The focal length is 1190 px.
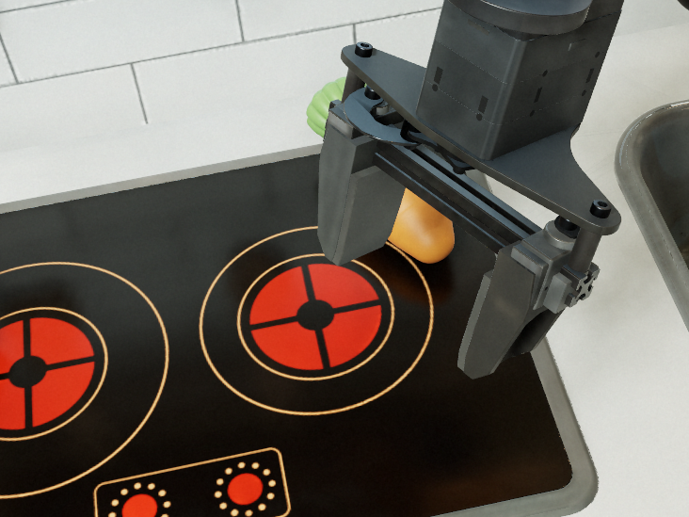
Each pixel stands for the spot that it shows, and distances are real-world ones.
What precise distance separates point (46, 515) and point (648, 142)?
0.954 feet

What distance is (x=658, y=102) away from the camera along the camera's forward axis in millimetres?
528

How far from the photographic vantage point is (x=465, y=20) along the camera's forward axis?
30.5 centimetres

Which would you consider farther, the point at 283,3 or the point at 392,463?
the point at 283,3

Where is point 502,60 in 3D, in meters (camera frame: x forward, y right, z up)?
(0.301, 0.040, 0.050)

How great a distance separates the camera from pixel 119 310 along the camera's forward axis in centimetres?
47.1

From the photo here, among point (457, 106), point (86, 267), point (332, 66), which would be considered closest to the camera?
point (457, 106)

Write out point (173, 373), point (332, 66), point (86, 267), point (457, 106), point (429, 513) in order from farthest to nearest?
point (332, 66) → point (86, 267) → point (173, 373) → point (429, 513) → point (457, 106)

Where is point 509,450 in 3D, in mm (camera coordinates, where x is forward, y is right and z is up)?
(418, 58, -68)

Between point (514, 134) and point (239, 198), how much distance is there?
20.7cm

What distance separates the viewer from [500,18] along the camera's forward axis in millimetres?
290

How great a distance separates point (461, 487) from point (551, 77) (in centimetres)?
15.9

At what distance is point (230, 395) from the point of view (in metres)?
0.44

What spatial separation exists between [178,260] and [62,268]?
0.05 m

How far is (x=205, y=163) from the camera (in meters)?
0.53

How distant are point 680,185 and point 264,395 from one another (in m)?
0.22

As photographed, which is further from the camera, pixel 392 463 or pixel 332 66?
pixel 332 66

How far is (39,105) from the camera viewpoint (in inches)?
20.57

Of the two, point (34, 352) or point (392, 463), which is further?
point (34, 352)

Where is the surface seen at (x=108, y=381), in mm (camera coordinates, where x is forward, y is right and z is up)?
(450, -89, -47)

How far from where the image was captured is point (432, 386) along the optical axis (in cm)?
43.8

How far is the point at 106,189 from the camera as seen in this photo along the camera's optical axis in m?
0.51
